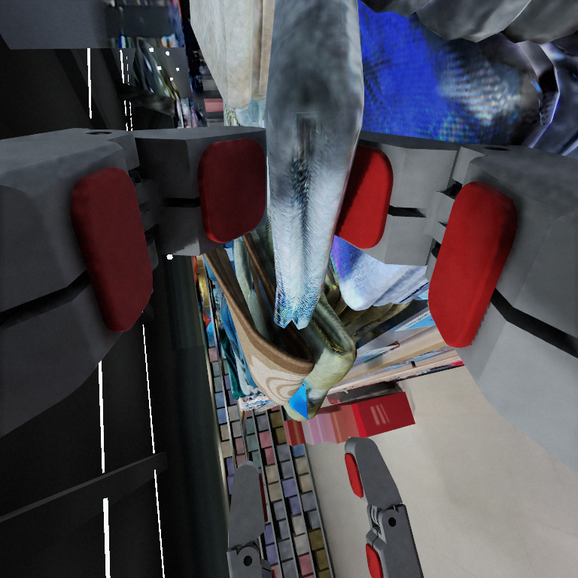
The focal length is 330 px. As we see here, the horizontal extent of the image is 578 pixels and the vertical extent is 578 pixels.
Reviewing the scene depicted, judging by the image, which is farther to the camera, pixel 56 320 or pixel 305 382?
pixel 305 382

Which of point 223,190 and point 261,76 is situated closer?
point 223,190

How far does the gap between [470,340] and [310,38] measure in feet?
0.226

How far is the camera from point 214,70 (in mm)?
272

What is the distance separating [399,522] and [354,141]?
0.895 ft

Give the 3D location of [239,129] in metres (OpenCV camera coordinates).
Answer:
(-0.017, -0.056, 0.115)

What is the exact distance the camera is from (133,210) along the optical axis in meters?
0.069

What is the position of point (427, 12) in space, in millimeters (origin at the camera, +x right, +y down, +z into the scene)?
(31, -63, 75)

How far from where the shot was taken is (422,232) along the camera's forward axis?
0.098m

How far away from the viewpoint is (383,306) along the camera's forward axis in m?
0.257

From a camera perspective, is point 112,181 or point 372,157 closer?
point 112,181

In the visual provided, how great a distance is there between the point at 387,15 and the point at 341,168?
0.309 feet

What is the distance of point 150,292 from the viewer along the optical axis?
0.079 metres

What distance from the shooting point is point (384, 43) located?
13.4 centimetres

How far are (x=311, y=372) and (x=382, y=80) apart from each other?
182 mm

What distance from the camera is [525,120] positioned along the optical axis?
8.7 centimetres

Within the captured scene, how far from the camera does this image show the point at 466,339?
6.2 centimetres
